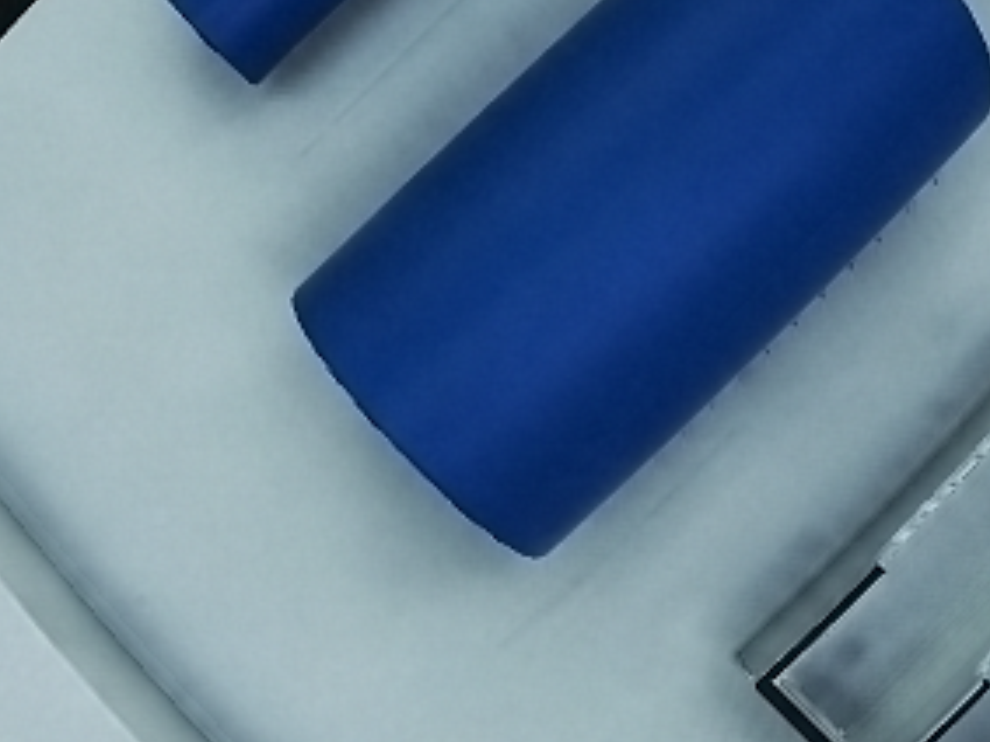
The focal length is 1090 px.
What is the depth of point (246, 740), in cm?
11.2
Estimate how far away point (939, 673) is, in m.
0.100
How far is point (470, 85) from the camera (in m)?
0.116
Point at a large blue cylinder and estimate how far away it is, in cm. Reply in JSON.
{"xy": [732, 127], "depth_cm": 8.0}
